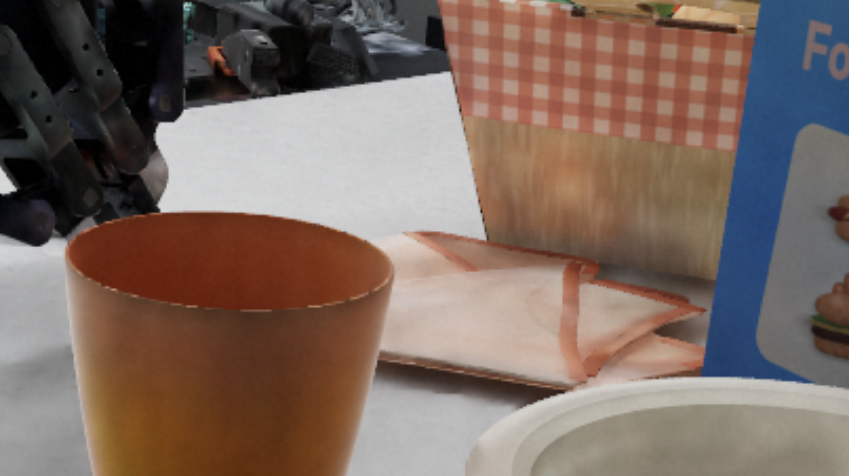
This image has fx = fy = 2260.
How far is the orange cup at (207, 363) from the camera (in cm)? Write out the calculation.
Physical size: about 7.0 cm
Edge pixels: (73, 351), (372, 379)
Apparent size = sqrt((372 - 73)^2 + (379 - 351)^2) = 300 px
Distance = focal length * physical size / apparent size = 2260 * 7.0 / 300 = 52.7 cm
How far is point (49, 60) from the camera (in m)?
0.670
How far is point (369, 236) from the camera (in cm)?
82.3
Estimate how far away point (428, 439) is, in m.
0.645
